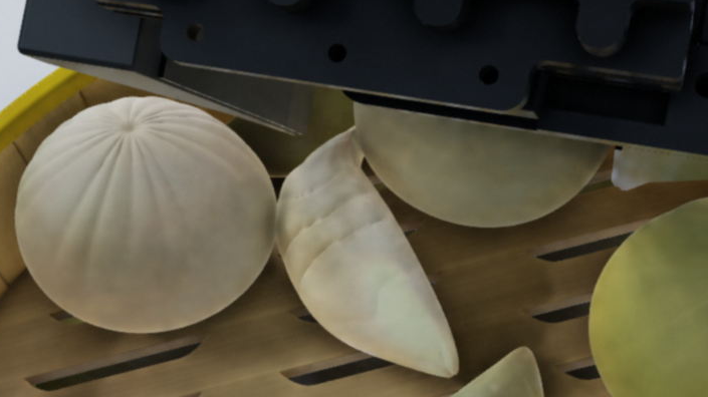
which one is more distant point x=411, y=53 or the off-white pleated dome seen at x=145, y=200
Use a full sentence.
Ranking point x=411, y=53 and the off-white pleated dome seen at x=145, y=200 by depth, the farther comes out as the off-white pleated dome seen at x=145, y=200.
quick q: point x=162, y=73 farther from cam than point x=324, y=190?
nope
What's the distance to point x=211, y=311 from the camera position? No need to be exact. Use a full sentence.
Relative to the camera, point x=211, y=311 sits at a depth of 25 centimeters.
